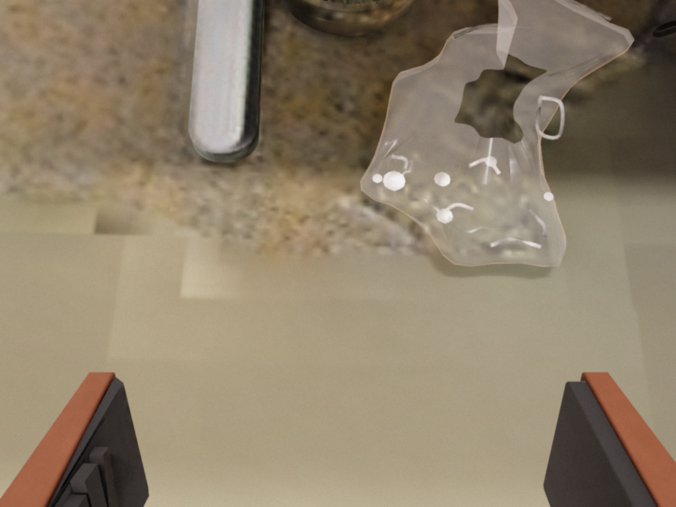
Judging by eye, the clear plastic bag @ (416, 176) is 59.1 cm from the camera.
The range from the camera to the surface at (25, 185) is 62.5 cm.
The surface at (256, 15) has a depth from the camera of 66.6 cm.
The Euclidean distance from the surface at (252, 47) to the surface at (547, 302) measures 41.0 cm.
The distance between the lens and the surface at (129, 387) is 55.8 cm.
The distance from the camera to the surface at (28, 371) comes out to 56.1 cm.
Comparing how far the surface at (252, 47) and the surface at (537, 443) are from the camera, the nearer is the surface at (537, 443).
